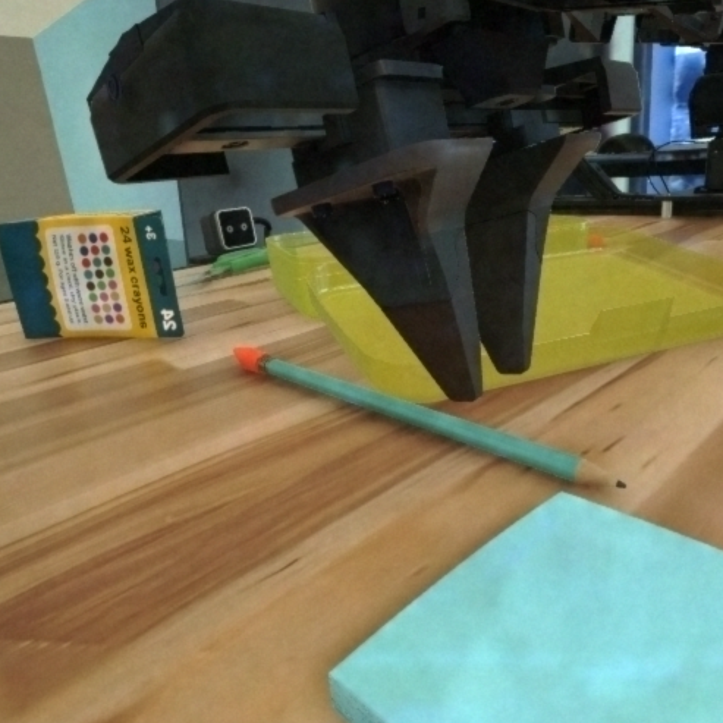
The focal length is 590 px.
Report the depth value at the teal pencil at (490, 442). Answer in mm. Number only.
184
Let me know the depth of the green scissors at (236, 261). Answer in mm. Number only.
571
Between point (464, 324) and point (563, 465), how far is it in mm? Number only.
50
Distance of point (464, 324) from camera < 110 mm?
no
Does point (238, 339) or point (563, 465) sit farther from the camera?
point (238, 339)
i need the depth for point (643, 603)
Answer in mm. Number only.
107
